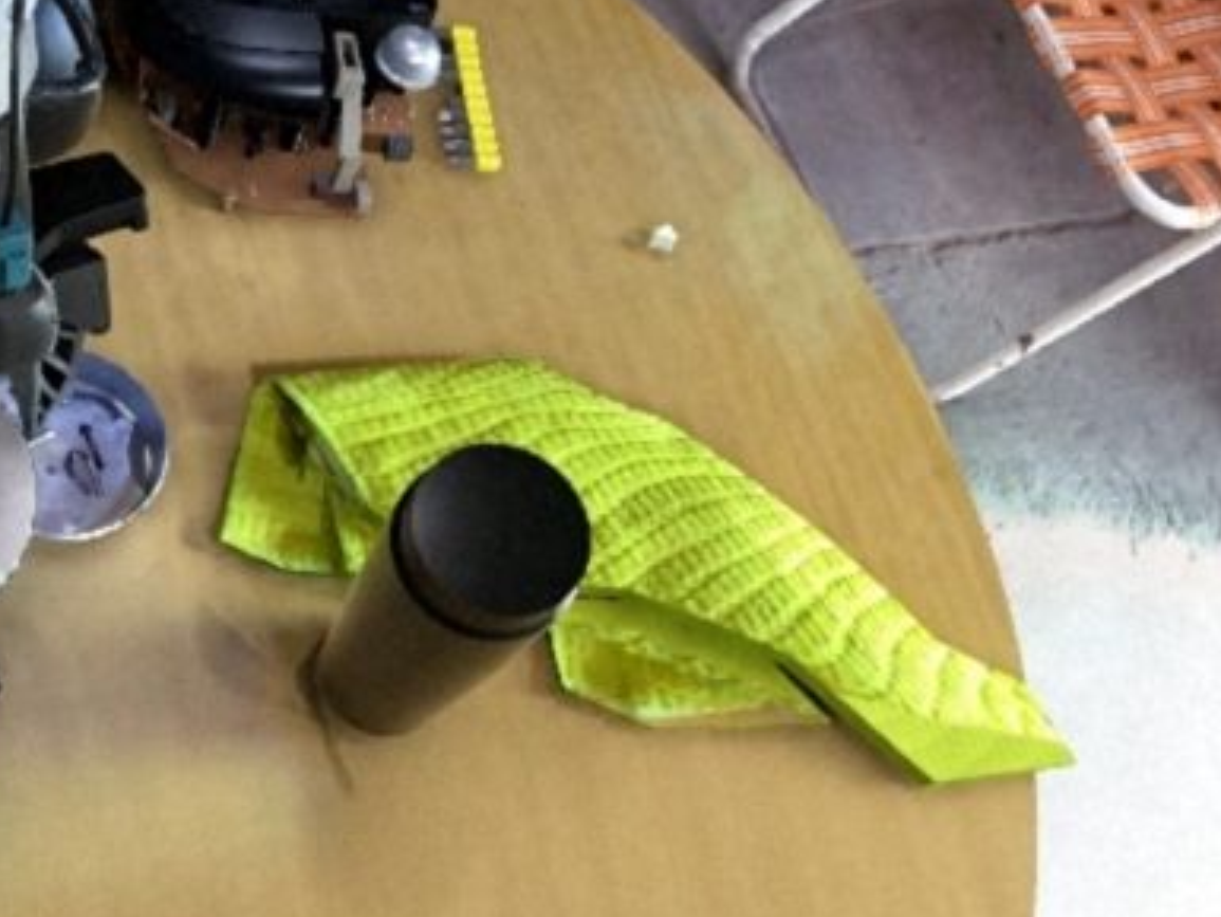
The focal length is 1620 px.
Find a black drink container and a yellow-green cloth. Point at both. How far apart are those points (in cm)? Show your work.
Black drink container: at (524, 547), depth ≈ 56.4 cm
Yellow-green cloth: at (334, 445), depth ≈ 71.3 cm
Difference across the image ≈ 10.6 cm
Depth difference = 71.3 - 56.4 = 14.9 cm
Total distance = √(difference across the image² + depth difference²) = √(10.6² + 14.9²) = 18.3 cm
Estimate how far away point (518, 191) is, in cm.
83.9
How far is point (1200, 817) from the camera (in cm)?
182.8
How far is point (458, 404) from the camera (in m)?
0.75
